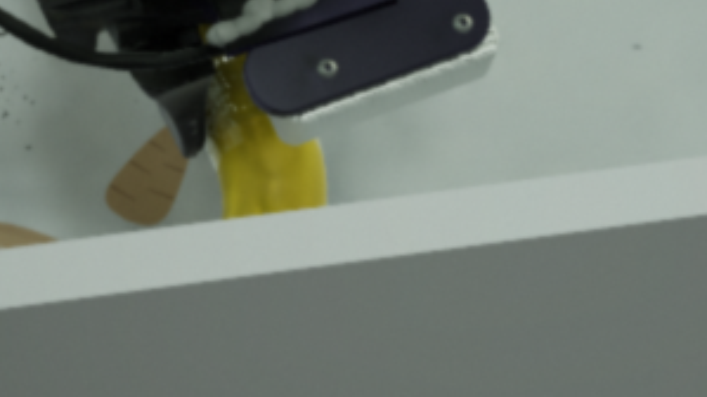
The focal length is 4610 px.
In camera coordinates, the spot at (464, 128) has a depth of 5.3 ft.
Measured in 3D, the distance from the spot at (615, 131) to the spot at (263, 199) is 0.6 ft.
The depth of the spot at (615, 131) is 5.3 ft.
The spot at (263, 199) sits 4.9 ft from the camera.
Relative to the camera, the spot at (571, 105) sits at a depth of 5.3 ft.
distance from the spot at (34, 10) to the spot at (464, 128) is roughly 0.5 ft
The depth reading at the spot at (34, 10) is 5.3 ft.
